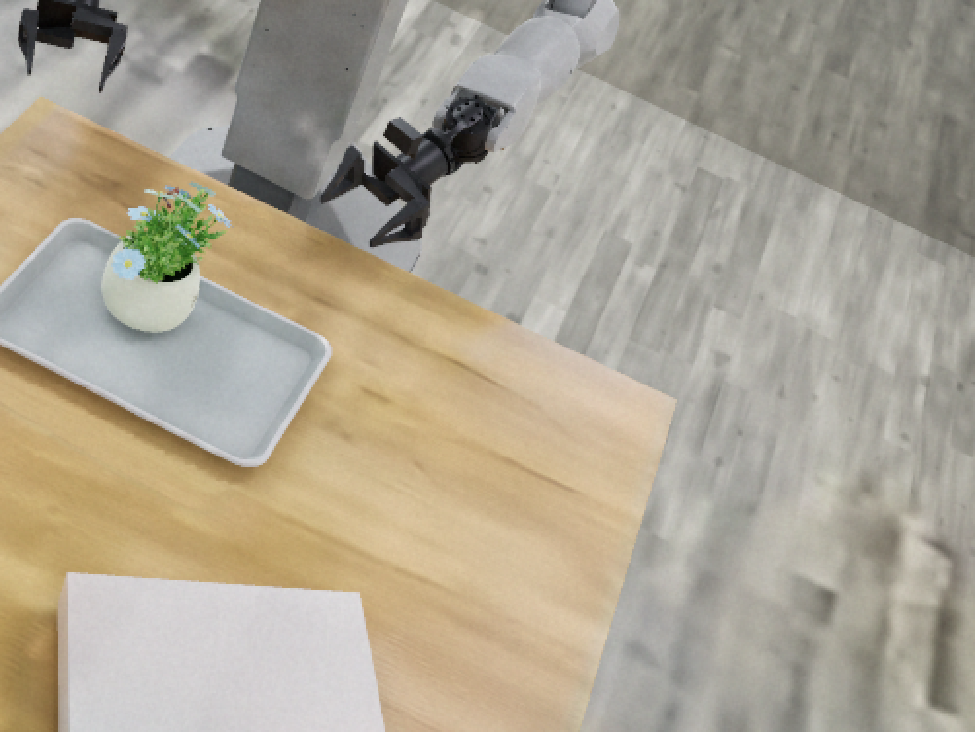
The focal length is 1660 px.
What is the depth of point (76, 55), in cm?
377.6
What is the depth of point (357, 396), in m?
2.096
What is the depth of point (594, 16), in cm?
243.4
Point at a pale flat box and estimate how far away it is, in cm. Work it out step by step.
Pixel: (193, 682)
Edges: (58, 691), (379, 701)
Span in the image = √((379 − 58)² + (701 − 691)²) = 321 px
Physical span ≈ 32.7 cm
Distance = focal length × physical span ÷ span in the image = 1660 × 32.7 ÷ 321 = 169.1 cm
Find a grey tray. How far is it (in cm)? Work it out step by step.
Pixel: (242, 405)
Edges: (15, 268), (297, 409)
Span in the image = √((297 − 15)² + (409 − 268)²) = 315 px
Physical span ≈ 39.0 cm
Distance = focal length × physical span ÷ span in the image = 1660 × 39.0 ÷ 315 = 205.5 cm
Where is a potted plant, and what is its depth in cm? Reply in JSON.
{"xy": [144, 273], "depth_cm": 199.2}
